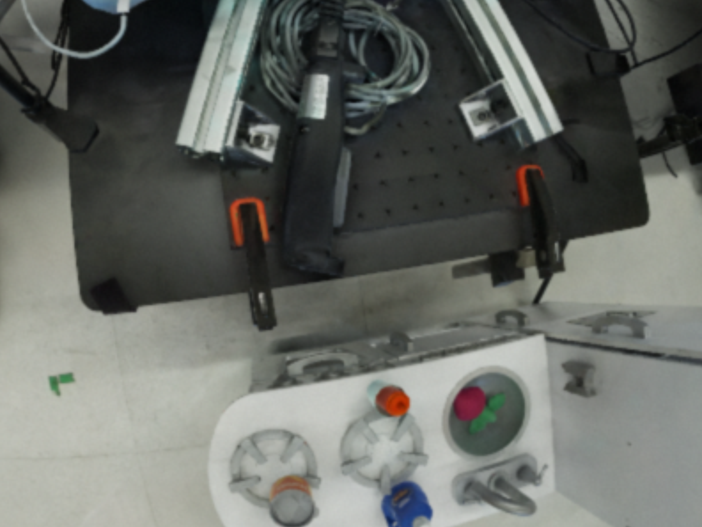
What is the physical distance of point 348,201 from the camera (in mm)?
425

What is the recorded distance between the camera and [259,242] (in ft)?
1.248

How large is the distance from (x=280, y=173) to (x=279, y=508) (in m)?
0.484

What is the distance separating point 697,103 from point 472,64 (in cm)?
142.3

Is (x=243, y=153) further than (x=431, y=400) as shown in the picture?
No

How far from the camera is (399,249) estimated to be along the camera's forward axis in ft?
1.453

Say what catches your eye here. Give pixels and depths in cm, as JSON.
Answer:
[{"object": "fridge door", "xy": [697, 327], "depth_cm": 58.2}, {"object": "gray sink bowl", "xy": [509, 416], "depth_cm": 82.4}, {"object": "coiled gray cable", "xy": [401, 41], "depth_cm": 41.5}]

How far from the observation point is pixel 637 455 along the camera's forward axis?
582mm

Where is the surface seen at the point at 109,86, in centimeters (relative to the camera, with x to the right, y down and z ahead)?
(-22.1, -16.1, 39.8)

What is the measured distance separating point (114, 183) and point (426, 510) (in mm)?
591

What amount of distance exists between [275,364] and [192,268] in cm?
59.1

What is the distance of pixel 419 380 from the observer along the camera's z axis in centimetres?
76.3

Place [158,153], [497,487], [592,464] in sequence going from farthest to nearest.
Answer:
[497,487]
[592,464]
[158,153]

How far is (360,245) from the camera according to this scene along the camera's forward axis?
1.431ft

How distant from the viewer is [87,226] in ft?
1.285

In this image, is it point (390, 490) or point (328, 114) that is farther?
point (390, 490)

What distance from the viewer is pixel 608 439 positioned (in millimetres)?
647

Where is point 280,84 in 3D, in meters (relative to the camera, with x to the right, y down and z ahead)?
(-0.059, -0.153, 0.404)
